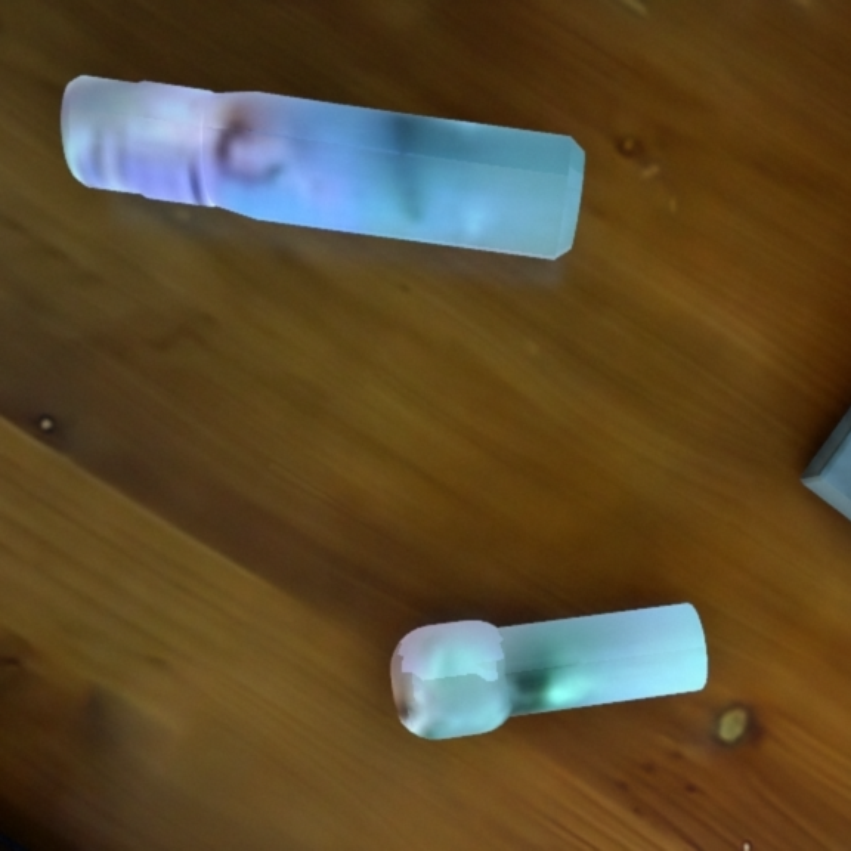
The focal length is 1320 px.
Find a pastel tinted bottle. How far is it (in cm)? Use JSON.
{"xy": [288, 157], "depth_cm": 41.4}
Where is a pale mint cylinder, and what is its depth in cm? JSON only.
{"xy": [464, 696], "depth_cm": 41.0}
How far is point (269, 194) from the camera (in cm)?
42.0
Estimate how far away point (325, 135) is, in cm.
41.6
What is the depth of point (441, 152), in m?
0.418
